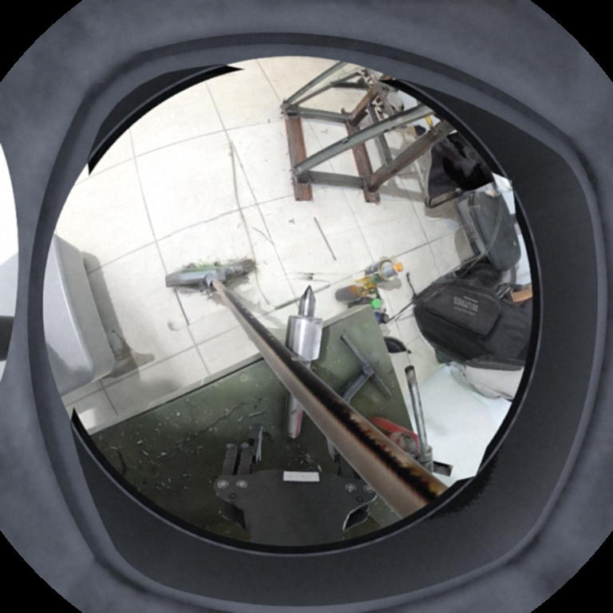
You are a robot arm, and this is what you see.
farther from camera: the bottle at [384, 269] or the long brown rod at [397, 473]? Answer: the bottle
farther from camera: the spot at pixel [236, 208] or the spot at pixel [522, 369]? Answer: the spot at pixel [236, 208]
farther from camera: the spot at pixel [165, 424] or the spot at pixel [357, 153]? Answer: the spot at pixel [357, 153]
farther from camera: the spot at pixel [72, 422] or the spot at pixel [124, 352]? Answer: the spot at pixel [124, 352]
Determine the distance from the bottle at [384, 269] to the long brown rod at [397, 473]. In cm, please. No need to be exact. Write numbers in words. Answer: one hundred seven centimetres
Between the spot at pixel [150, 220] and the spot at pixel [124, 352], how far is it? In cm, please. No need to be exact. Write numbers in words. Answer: fifty-two centimetres
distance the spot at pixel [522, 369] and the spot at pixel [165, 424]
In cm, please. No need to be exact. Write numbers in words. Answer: one hundred two centimetres
